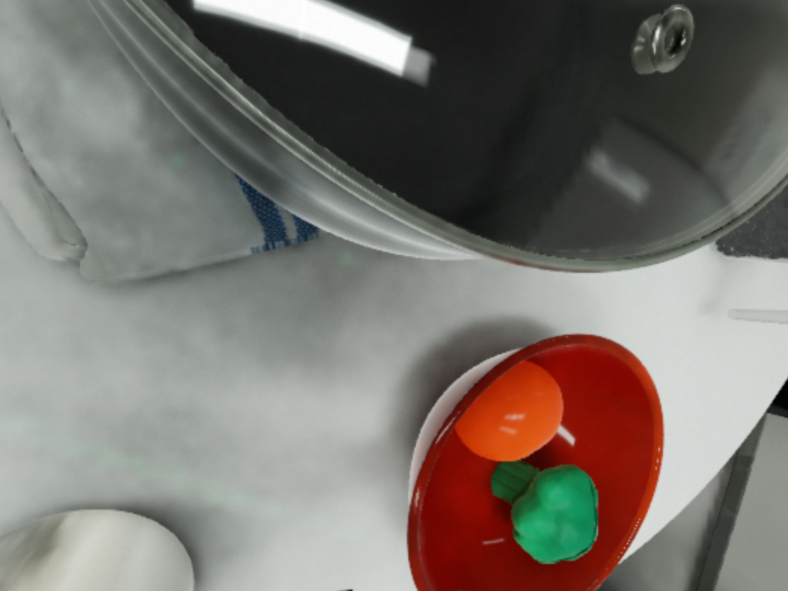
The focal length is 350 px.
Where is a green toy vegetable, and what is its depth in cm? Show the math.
Position in the image: (562, 531)
Edges: (544, 469), (544, 563)
Size in the image = 563 - 469 = 94 px
Actual size ≈ 5.0 cm
Distance from the camera = focal length · actual size / size in the image = 350 · 5.0 / 94 = 18.6 cm
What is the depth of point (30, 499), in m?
0.140
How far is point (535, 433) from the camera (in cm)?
16.0
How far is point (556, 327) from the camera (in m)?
0.229
